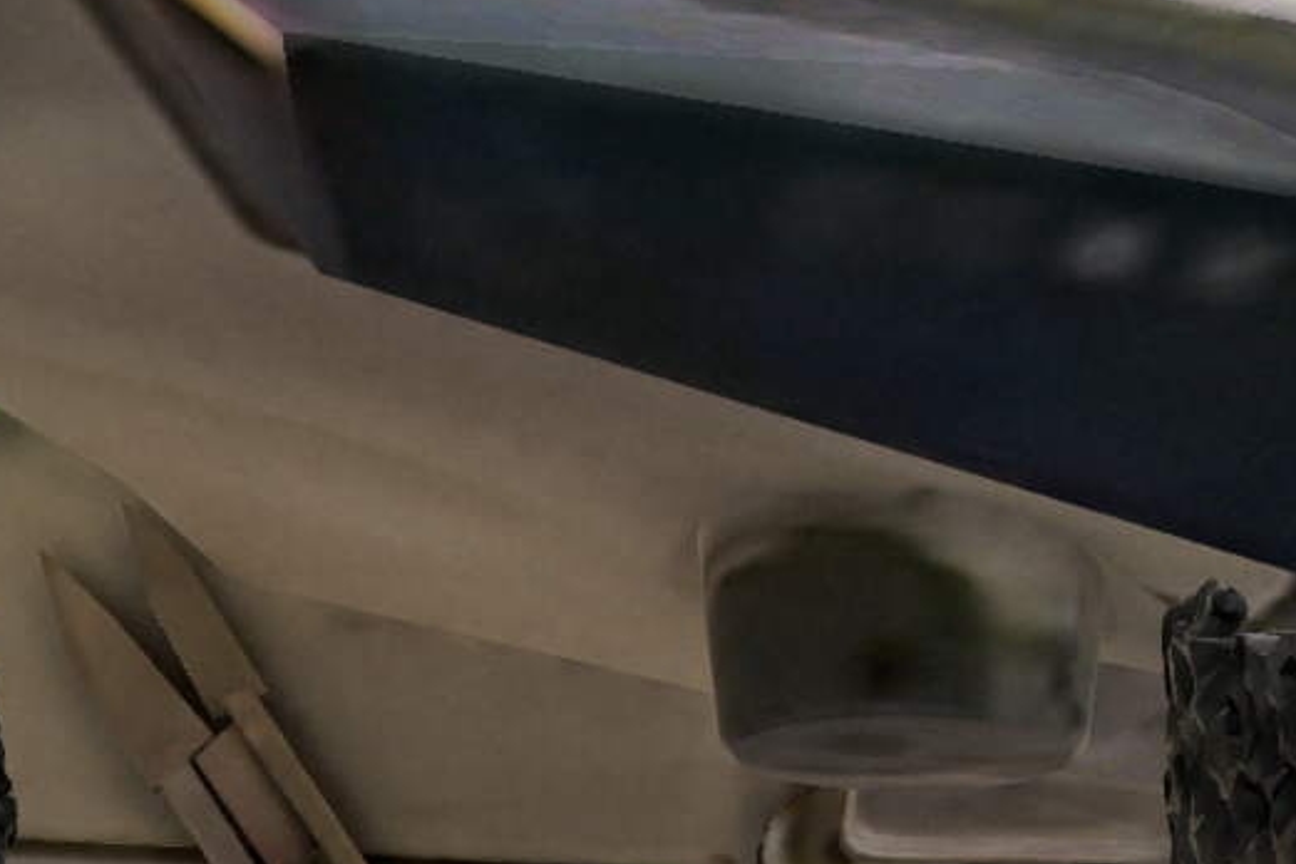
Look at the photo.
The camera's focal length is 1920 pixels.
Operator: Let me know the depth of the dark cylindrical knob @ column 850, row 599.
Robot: 233 millimetres.
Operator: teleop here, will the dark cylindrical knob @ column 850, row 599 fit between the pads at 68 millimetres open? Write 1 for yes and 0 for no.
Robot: 1
